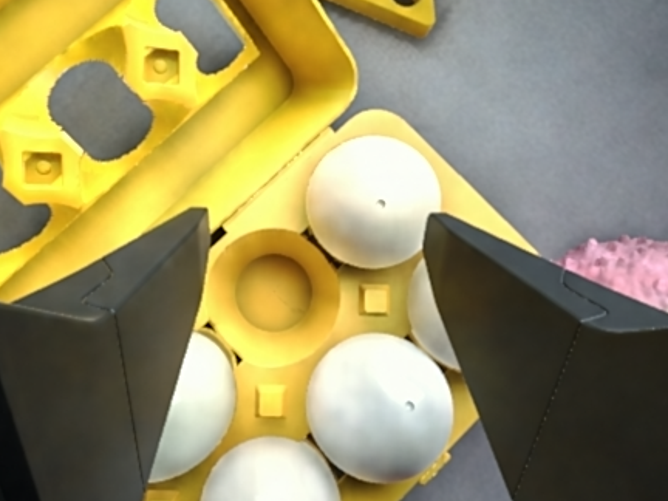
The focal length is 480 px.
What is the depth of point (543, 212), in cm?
18.0
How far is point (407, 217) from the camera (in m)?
0.124
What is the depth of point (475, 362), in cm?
8.8
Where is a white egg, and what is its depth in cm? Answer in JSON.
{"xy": [390, 436], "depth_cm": 11.6}
